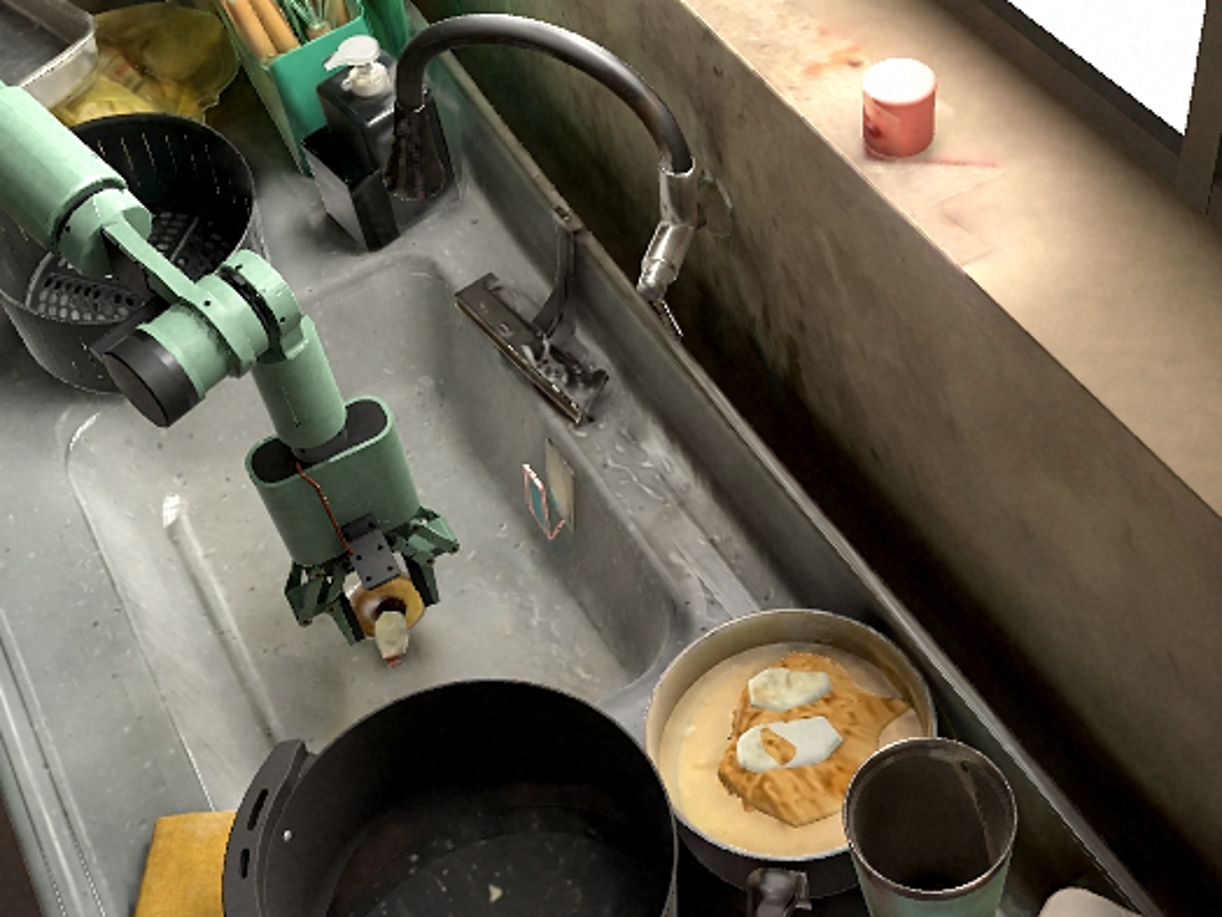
The candle stub — how wide is it in reality in cm?
=> 3.9 centimeters
Checking: how far is the air fryer pan at (360, 848) from the chrome tap valve at (672, 239) in cm?
=> 44.3 centimeters
Where along the depth axis is the saucepan, counting from the camera in cm?
=> 99.3 centimeters
